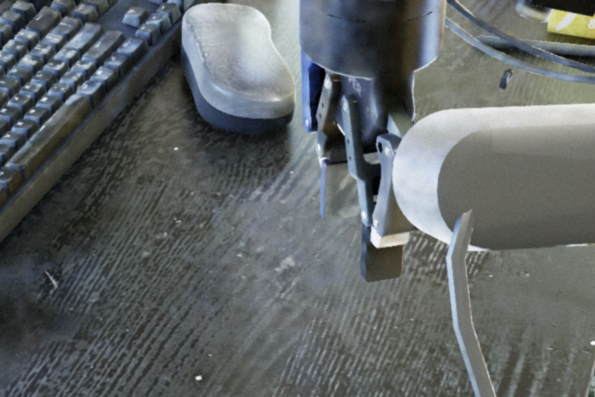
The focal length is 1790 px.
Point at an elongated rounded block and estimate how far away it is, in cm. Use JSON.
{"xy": [252, 75], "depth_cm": 135.9}
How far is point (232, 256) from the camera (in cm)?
124.5
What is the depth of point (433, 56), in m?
0.903
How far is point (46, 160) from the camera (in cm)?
130.6
